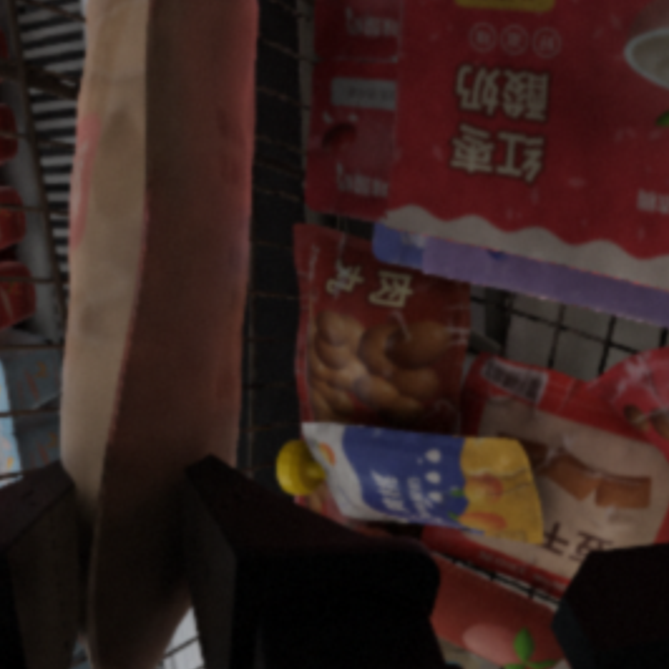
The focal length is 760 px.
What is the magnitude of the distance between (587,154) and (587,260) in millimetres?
36

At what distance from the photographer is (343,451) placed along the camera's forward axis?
1.307 feet

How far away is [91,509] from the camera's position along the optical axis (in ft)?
0.388

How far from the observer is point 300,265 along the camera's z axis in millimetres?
430

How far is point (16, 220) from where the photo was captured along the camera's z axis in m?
0.547

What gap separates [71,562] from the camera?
123 millimetres

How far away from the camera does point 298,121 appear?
62.0cm

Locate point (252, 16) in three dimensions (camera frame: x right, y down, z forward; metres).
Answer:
(-0.017, -0.074, 0.165)

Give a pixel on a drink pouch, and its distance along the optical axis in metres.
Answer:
[504, 486], 0.355 metres

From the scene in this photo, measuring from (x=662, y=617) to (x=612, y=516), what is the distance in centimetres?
30.0

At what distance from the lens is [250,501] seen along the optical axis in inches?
4.64

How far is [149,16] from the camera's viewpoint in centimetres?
11.8

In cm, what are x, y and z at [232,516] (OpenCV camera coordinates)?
(-1.5, 2.7, 10.9)
